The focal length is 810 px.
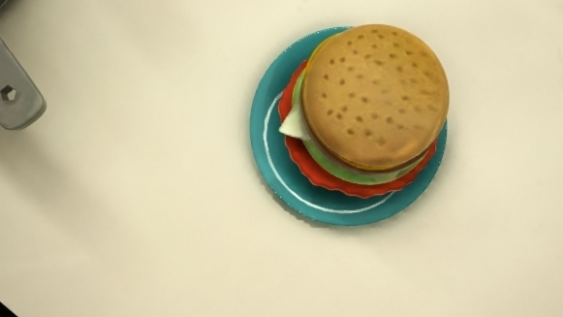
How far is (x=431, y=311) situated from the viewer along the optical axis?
1.360 ft

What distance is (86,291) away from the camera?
1.378ft

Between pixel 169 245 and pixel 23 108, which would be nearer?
pixel 23 108

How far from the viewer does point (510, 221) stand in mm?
419

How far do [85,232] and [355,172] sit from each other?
0.146 m

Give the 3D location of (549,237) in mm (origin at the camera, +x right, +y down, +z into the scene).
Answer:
(139, 41, 417)

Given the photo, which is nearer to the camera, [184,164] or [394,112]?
[394,112]

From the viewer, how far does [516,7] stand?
0.433 m

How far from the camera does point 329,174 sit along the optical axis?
0.397 metres

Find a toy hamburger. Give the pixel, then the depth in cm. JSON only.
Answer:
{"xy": [368, 86], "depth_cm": 35.6}

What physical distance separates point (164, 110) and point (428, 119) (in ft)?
0.478

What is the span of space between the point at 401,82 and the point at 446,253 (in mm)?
107

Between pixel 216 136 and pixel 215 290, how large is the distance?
0.262ft

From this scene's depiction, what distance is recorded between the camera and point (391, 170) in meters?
0.376

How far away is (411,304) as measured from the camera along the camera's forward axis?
0.415 metres

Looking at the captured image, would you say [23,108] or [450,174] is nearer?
[23,108]

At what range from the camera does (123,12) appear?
17.22 inches

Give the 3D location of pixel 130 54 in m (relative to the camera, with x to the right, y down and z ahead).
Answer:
(-0.080, -0.055, 0.434)
